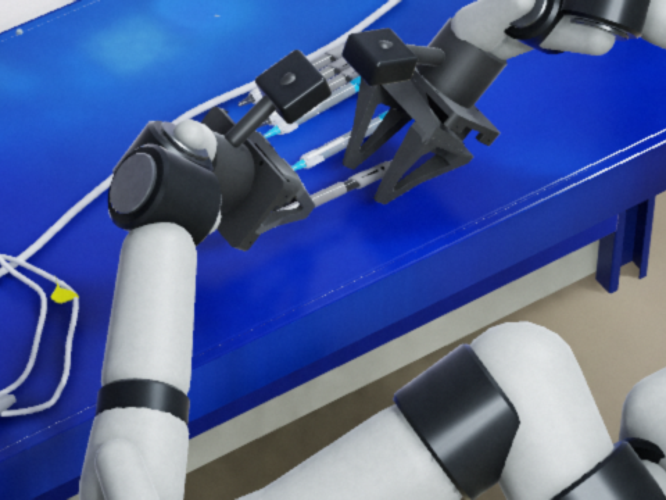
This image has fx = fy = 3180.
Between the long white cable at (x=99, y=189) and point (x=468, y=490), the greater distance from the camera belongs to the long white cable at (x=99, y=189).
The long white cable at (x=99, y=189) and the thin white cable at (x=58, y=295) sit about 0.4 feet from each other.
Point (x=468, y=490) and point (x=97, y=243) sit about 1.7 feet from each other.
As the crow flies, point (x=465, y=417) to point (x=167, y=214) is 0.9 feet.
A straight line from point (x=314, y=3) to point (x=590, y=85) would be 0.8 feet long.
